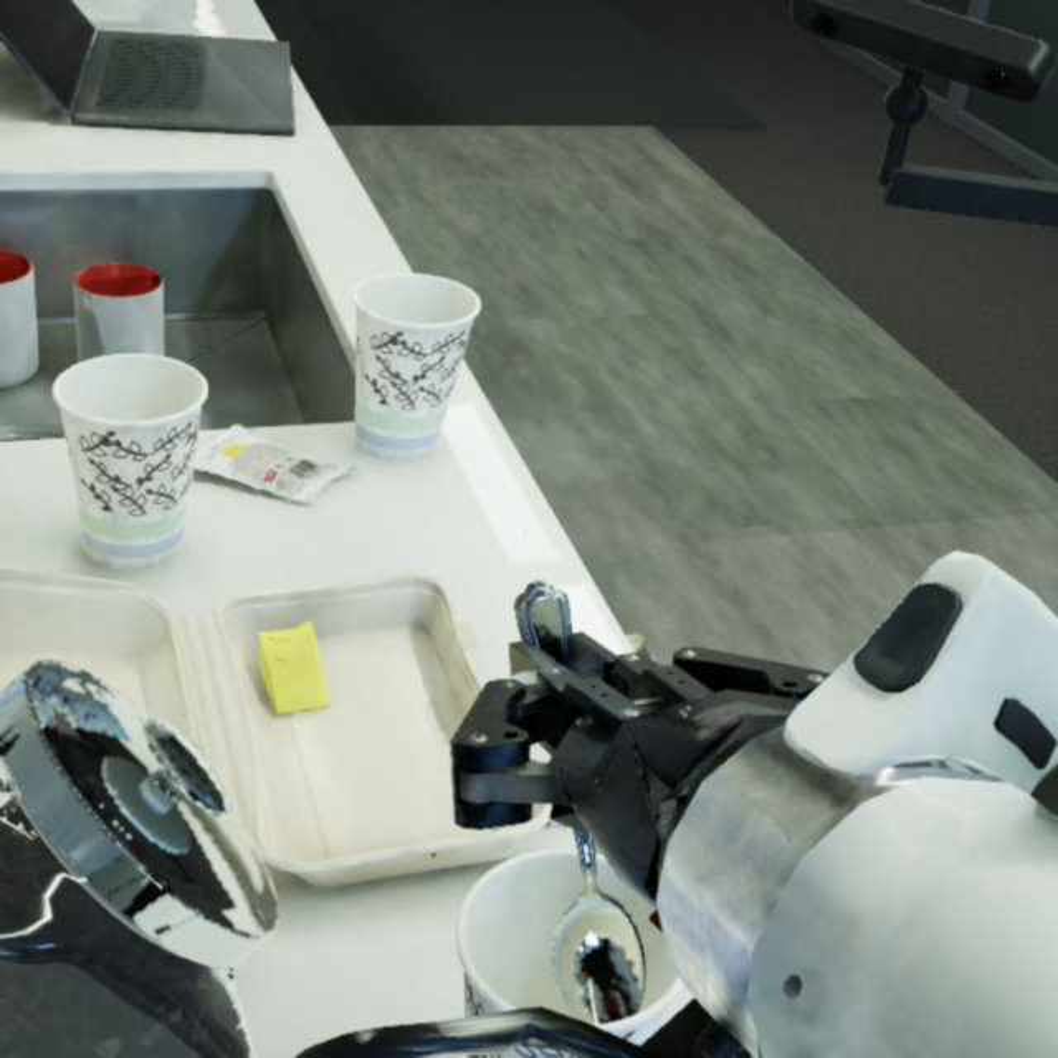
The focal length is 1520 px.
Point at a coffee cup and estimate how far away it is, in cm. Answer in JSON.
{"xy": [402, 319], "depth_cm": 109.7}
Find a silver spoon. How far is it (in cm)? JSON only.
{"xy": [612, 959], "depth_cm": 57.2}
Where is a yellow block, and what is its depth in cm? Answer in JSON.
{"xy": [301, 691], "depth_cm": 83.8}
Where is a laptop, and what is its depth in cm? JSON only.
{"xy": [169, 66], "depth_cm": 179.4}
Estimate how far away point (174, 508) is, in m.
0.923
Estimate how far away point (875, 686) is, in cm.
36.2
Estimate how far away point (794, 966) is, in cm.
32.0
